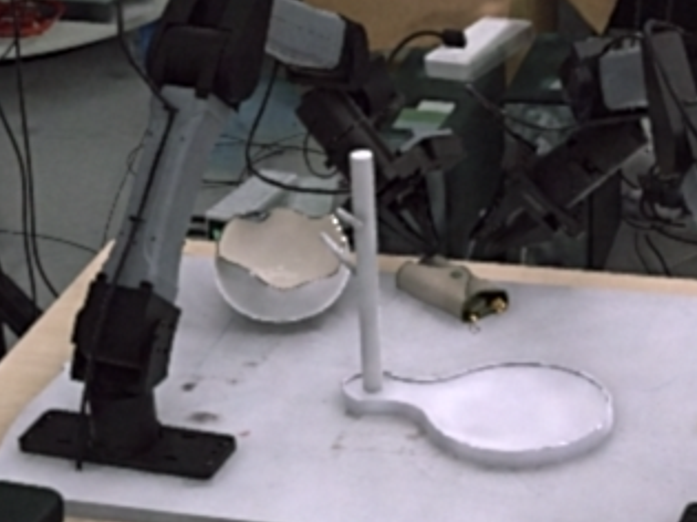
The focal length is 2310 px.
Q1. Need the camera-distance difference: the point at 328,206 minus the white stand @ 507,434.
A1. 1.67 metres behind.

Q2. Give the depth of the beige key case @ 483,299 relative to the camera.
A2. Its depth is about 2.35 metres.

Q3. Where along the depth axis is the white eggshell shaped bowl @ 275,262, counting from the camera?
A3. It's 2.43 metres away.

